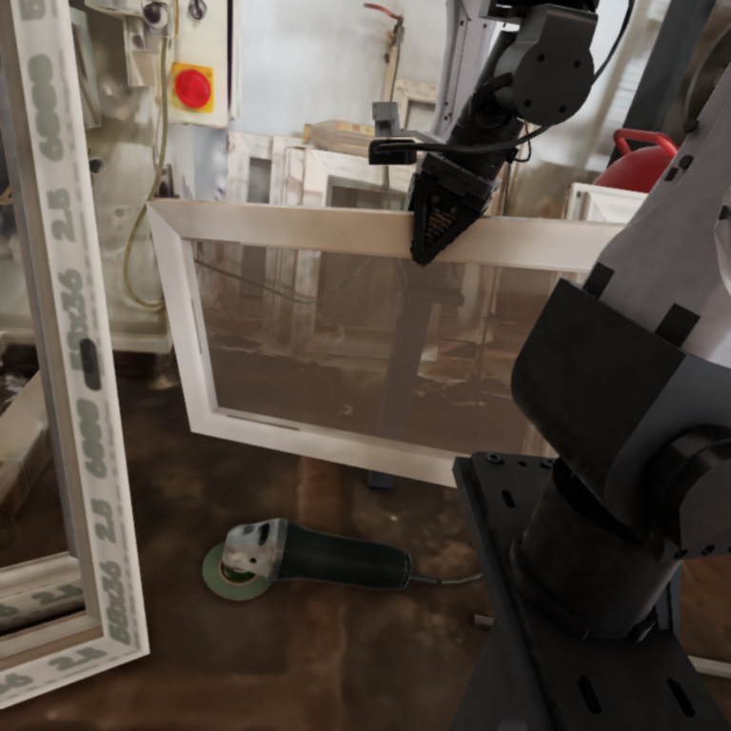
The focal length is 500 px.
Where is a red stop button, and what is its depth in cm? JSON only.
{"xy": [187, 86], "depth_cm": 90.6}
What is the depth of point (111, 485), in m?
0.531
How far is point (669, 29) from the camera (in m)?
1.239
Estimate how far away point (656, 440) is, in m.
0.163
